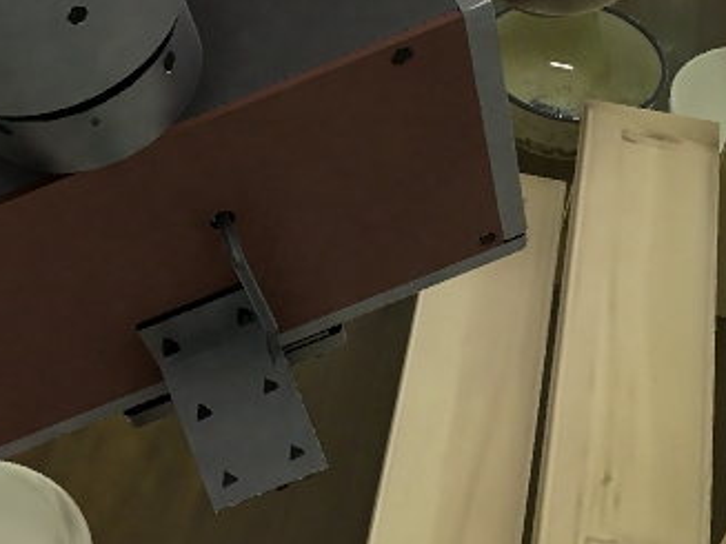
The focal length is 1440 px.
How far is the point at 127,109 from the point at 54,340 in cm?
6.8

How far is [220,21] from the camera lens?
28.1cm

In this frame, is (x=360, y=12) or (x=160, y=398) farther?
(x=160, y=398)

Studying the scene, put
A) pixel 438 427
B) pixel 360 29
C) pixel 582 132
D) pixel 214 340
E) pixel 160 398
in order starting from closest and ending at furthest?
pixel 360 29 → pixel 214 340 → pixel 160 398 → pixel 438 427 → pixel 582 132

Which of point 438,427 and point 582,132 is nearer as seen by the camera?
point 438,427

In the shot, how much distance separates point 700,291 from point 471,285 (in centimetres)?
12.2

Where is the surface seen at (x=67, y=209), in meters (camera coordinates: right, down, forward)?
(-0.057, -0.012, 0.274)

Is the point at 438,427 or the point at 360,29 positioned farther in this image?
the point at 438,427

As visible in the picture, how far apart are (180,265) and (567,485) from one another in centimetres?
32.5

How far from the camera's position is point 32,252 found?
280 mm

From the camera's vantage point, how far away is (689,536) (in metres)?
0.577

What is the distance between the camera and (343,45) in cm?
27.2

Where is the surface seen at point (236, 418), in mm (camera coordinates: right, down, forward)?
(-28, 33, 320)

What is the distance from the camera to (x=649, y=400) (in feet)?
2.040

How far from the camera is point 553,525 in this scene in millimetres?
575

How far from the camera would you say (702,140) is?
73.8 cm

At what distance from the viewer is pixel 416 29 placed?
271 millimetres

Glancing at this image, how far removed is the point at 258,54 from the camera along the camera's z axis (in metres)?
0.275

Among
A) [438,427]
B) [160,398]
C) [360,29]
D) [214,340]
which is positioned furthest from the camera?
[438,427]

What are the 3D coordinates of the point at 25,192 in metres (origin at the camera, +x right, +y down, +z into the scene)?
(-0.063, -0.015, 0.267)

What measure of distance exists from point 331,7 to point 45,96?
0.203 feet

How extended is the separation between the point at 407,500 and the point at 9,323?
37.6cm

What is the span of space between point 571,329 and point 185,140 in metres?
0.398
